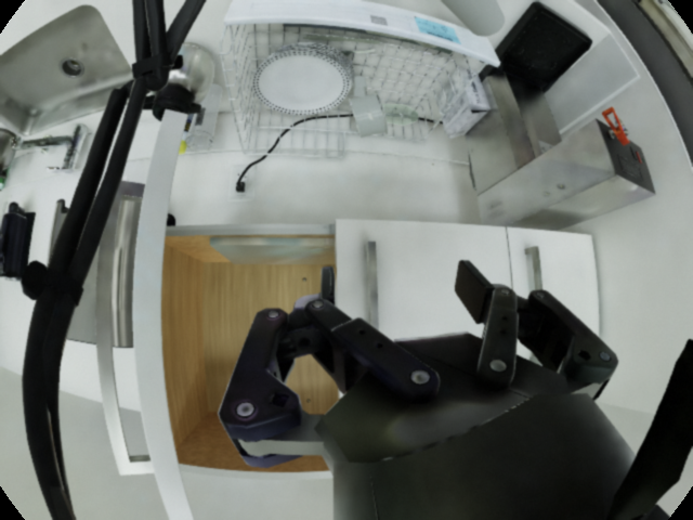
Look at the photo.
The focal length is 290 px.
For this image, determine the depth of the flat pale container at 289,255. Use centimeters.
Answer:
57.1 cm
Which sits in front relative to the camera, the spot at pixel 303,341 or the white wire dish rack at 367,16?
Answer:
the spot at pixel 303,341
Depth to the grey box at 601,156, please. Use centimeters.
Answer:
31.1 cm
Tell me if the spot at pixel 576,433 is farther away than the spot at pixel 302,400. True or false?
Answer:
false
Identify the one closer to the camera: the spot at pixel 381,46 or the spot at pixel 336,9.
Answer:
the spot at pixel 336,9
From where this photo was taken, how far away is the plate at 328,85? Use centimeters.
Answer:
66.5 cm
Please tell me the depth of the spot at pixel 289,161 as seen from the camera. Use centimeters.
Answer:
80.1 cm
